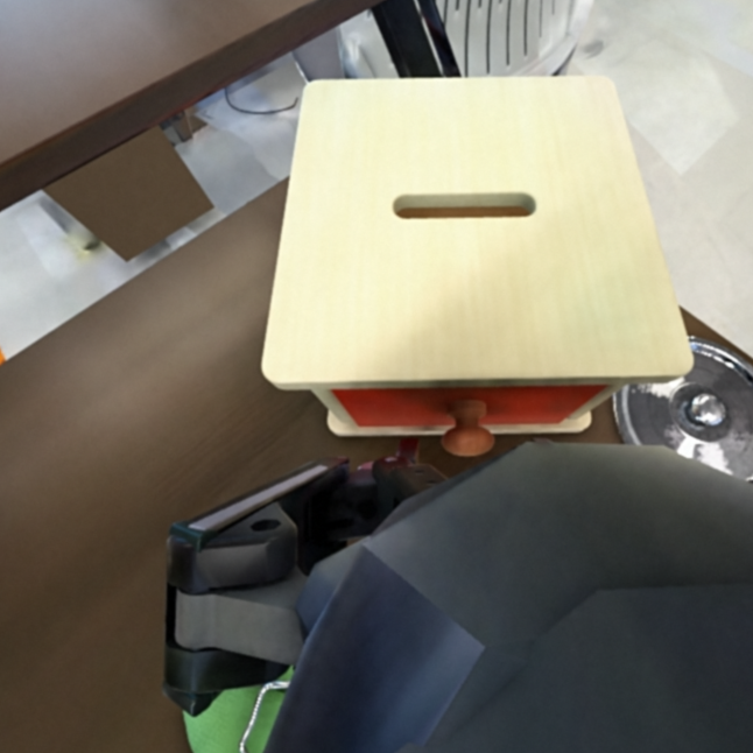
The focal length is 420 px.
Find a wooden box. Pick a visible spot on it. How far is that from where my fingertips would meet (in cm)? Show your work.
Where the fingertips would meet: pixel (475, 463), depth ≈ 18.0 cm
Wooden box: pixel (463, 227), depth ≈ 16.6 cm
Ahead = object depth - fingertip depth = 16.6 - 18.0 = -1.4 cm
Right of the fingertips ≈ -0.6 cm
Down from the fingertips ≈ -9.6 cm
Distance = √(ahead² + right² + down²) = √((-1.4)² + (-0.6)² + (-9.6)²) = 9.7 cm
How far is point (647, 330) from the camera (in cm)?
14.8
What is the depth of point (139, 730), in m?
0.188
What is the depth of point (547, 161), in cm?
18.0
